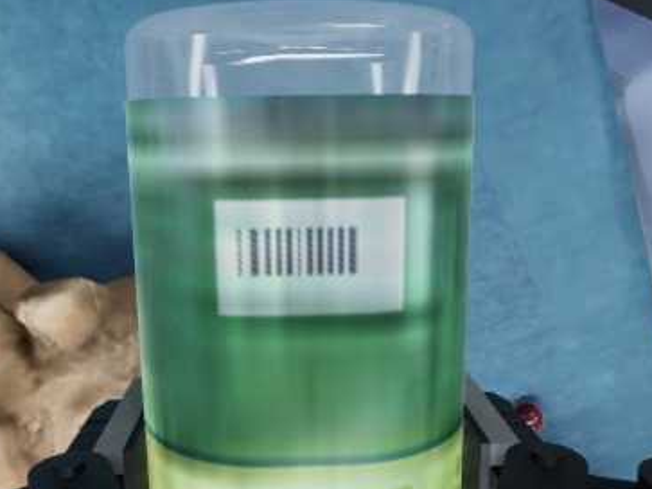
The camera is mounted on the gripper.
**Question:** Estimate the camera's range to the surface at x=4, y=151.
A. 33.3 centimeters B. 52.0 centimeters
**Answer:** A

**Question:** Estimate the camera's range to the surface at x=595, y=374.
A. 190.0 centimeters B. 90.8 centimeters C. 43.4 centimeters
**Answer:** C

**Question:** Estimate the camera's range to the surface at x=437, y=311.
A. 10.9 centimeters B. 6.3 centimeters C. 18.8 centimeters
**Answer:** A

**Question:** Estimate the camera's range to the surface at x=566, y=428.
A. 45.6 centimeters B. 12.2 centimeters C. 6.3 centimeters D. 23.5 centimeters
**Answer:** A

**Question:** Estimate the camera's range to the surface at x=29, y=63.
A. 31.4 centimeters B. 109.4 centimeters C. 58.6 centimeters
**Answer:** A

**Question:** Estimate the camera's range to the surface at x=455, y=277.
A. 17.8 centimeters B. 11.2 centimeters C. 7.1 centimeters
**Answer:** B

